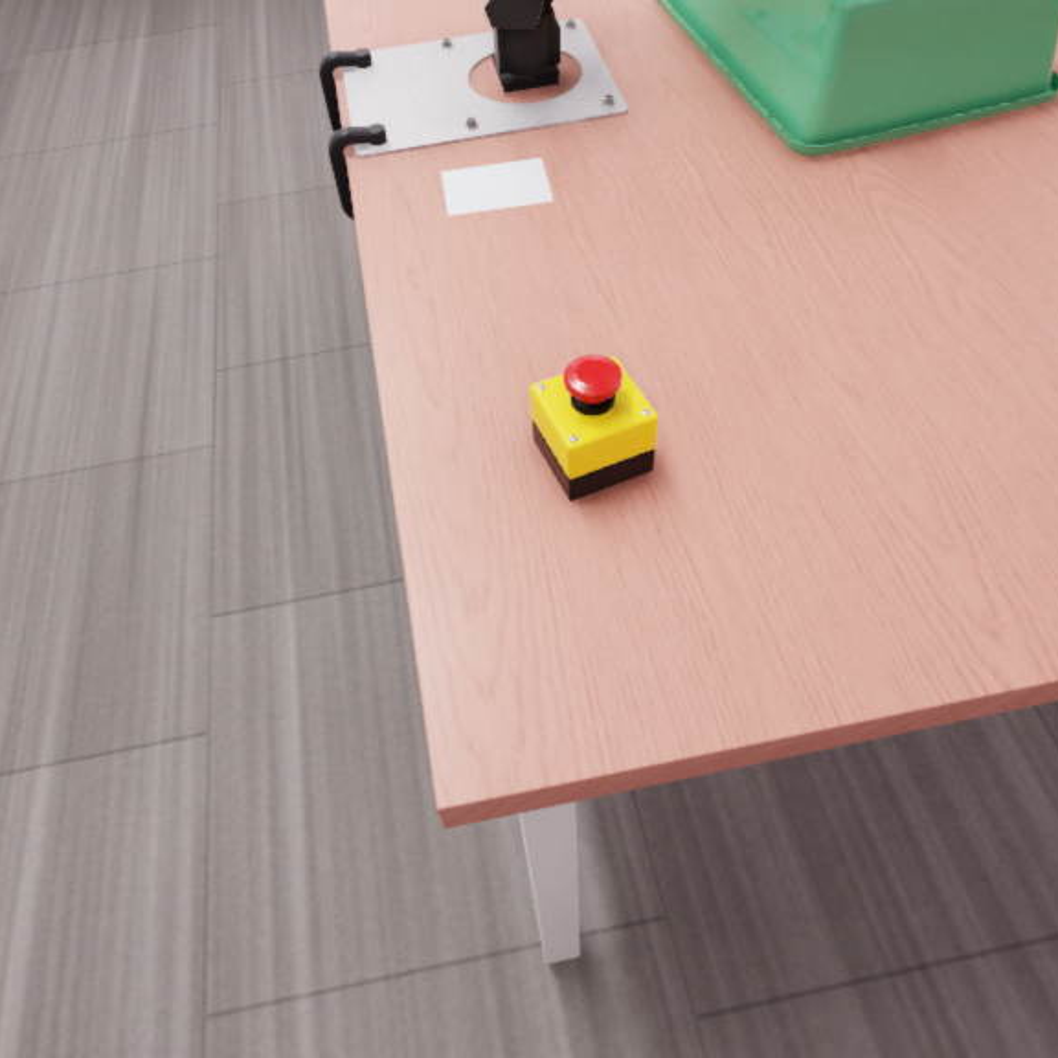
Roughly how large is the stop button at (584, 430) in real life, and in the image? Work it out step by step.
Real size ≈ 8.7 cm
Edge pixels: (543, 455), (644, 396)
Size in pixels = √((644 - 543)² + (455 - 396)²) = 117 px
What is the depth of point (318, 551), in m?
1.55
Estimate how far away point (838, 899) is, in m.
1.17
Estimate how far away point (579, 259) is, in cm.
80.5
